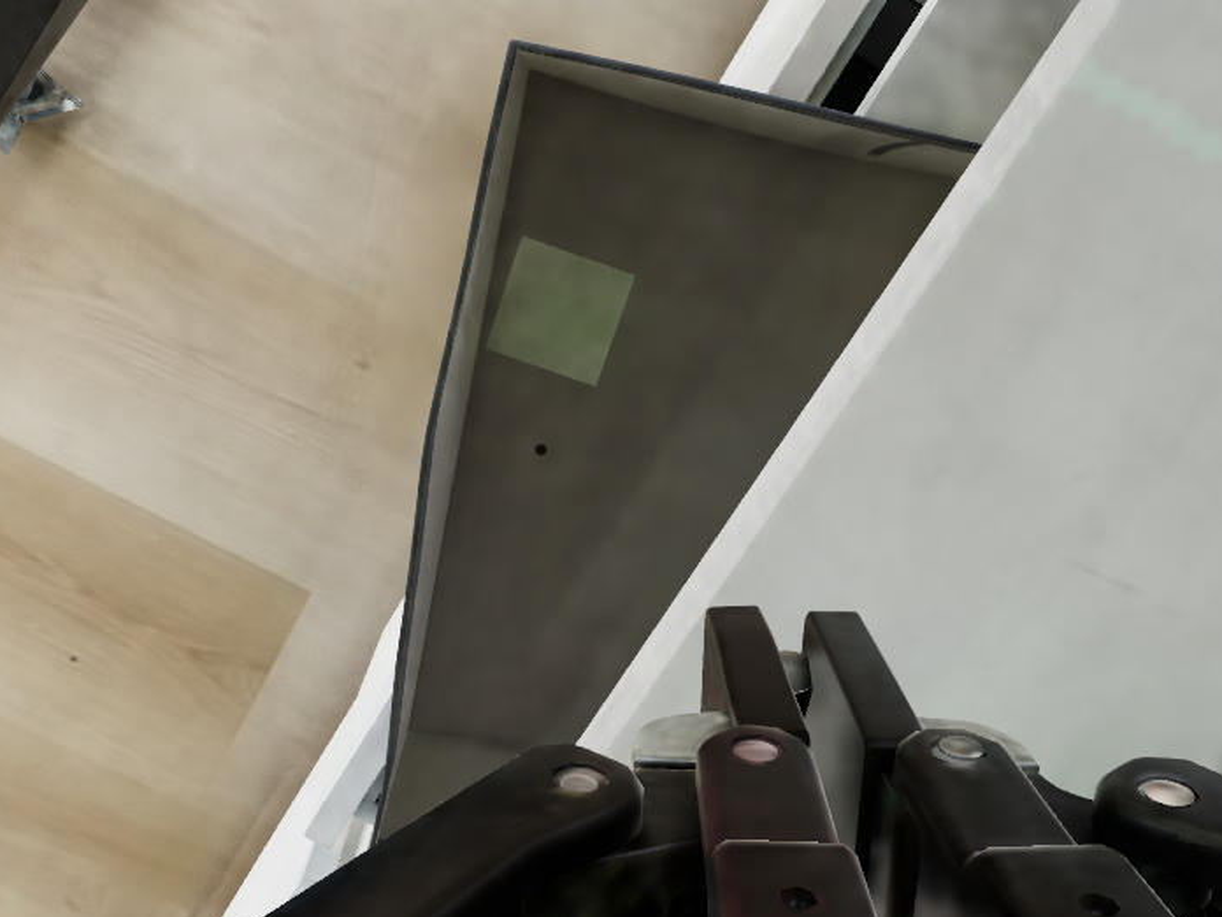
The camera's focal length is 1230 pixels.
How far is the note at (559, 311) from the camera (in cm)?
50.6
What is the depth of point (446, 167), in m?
0.876
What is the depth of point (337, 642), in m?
0.990
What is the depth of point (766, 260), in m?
0.503
